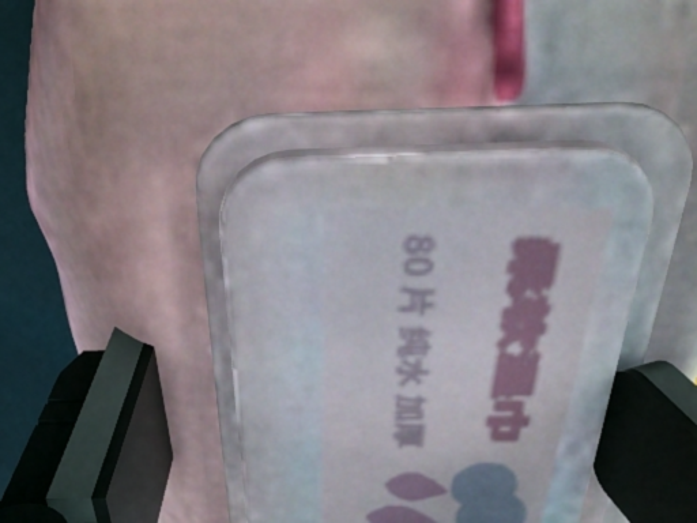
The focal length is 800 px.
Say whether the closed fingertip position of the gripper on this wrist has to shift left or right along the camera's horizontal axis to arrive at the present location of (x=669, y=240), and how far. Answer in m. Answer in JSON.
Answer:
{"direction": "right", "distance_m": 0.033}

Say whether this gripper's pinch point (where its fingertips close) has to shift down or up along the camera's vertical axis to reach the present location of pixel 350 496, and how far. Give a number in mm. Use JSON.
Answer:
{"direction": "down", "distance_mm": 19}

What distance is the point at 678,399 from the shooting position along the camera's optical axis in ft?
0.333

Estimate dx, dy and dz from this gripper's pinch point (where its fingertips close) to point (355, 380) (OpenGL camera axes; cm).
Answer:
(-0.6, 0.0, 1.9)

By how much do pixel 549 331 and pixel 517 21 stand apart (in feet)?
0.128

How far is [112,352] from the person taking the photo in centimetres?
11.0

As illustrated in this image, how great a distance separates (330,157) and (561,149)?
26 millimetres

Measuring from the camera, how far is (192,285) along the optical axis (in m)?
0.104

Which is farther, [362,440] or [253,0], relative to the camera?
[362,440]

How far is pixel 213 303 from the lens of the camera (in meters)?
0.104

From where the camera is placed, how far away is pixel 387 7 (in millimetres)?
88

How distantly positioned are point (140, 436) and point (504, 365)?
4.8 centimetres

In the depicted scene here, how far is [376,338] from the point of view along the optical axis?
4.04 inches

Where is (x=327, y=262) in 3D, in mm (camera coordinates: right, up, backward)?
(-3, 0, -96)

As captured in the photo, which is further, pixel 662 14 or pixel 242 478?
pixel 242 478

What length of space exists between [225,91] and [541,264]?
0.043 meters

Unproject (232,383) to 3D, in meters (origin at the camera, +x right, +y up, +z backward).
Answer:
(-0.016, -0.017, -0.111)

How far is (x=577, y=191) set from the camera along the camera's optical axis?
0.092m

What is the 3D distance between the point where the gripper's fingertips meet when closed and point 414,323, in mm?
25

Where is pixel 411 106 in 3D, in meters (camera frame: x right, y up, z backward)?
(0.007, 0.018, -0.091)

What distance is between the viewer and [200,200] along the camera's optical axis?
95 millimetres

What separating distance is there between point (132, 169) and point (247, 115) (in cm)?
1.6

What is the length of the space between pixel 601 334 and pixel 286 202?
4.5cm

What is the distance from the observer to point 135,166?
3.72 inches
